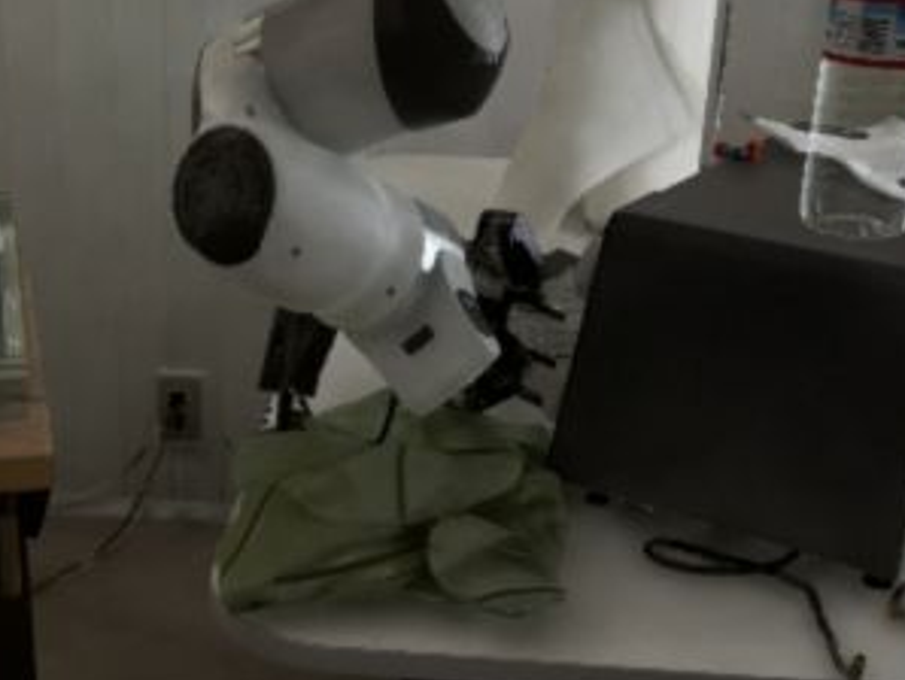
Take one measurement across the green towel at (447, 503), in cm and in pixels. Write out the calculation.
Physical size: about 20.8 cm
Opposite edges: (240, 499), (564, 506)
Size in the image = sqrt((564 - 240)^2 + (506 - 499)^2) = 324 px
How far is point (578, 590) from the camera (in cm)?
89.0
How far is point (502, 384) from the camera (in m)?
0.996
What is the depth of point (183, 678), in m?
2.146
